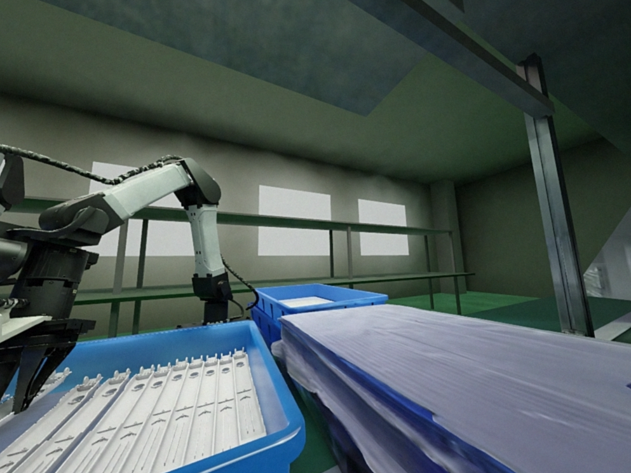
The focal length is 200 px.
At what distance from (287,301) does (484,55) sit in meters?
1.041

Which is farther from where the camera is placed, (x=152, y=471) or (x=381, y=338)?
(x=381, y=338)

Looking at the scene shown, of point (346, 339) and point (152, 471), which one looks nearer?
point (152, 471)

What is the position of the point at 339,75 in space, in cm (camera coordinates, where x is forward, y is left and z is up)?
(52.5, -6.5, 41.6)

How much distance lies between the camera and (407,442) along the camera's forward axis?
0.500ft

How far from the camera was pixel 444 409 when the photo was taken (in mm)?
149

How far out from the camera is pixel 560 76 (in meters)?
0.586

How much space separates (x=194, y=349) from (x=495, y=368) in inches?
19.84

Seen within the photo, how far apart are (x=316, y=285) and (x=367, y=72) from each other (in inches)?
38.34

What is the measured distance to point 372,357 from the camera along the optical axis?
242 millimetres

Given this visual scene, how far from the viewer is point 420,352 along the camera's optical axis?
10.07 inches

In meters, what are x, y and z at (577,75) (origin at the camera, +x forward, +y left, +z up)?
(0.584, -0.779, 0.473)

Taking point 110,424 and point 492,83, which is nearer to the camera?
point 110,424

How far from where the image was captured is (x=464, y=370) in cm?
20.6

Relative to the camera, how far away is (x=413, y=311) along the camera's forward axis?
510 mm

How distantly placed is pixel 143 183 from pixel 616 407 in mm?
670

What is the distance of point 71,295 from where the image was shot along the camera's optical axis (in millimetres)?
301
